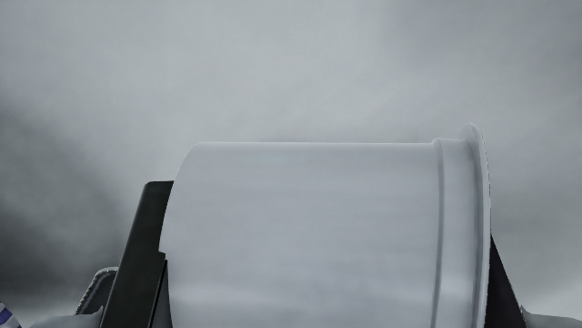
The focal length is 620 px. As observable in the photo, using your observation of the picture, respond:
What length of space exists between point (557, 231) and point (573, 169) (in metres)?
0.04

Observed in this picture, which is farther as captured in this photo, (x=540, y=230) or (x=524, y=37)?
(x=540, y=230)

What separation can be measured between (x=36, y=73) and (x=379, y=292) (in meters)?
0.12

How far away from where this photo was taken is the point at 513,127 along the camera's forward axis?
17.5 cm

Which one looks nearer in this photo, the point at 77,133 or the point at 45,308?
the point at 77,133

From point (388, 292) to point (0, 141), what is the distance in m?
0.14

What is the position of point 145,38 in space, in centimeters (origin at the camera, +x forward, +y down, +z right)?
(15.3, -3.1, -3.6)

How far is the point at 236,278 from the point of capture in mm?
86

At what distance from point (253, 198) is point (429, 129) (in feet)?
0.32

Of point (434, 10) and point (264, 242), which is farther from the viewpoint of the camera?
point (434, 10)

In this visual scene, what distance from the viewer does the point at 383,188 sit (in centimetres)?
8.8

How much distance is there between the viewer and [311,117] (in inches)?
6.82

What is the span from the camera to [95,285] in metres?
0.24

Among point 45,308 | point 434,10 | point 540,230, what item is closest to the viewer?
point 434,10

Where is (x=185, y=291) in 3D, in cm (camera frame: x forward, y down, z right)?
(8.8, 1.8, -1.5)

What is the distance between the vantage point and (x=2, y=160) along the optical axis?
0.19 m

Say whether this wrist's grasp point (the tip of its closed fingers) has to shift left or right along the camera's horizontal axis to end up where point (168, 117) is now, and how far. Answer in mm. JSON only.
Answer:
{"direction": "left", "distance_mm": 37}

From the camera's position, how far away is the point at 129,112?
172 millimetres

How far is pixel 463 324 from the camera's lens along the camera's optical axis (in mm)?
80

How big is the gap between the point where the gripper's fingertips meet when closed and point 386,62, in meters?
0.06

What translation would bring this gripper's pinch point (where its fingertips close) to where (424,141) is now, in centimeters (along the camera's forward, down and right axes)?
(6.9, -1.6, 3.6)

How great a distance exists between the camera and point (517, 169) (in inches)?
7.45

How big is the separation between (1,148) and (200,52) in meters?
0.07

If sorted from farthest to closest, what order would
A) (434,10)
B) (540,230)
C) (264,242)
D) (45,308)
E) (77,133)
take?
(45,308) → (540,230) → (77,133) → (434,10) → (264,242)

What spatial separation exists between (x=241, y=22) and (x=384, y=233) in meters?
0.08

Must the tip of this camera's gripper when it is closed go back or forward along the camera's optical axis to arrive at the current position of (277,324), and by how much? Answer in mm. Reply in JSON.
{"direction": "back", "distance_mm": 25}

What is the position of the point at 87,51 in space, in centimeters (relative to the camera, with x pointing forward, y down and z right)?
(15.6, -2.8, -5.1)
